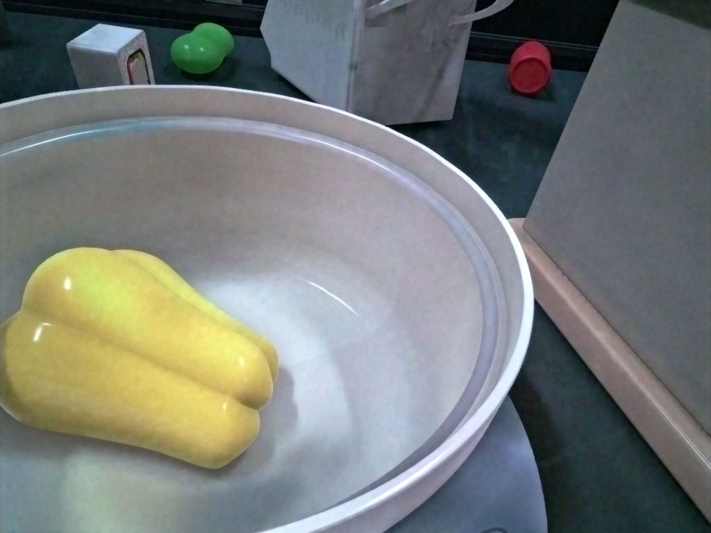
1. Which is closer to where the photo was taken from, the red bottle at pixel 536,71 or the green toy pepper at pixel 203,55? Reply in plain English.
The green toy pepper.
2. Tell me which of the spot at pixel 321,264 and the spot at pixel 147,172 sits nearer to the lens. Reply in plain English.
The closer one is the spot at pixel 147,172.
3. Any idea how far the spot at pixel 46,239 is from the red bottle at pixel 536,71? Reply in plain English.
Roughly 334 mm.
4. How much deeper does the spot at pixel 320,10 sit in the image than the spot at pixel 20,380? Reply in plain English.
The spot at pixel 320,10 is farther by 148 mm.
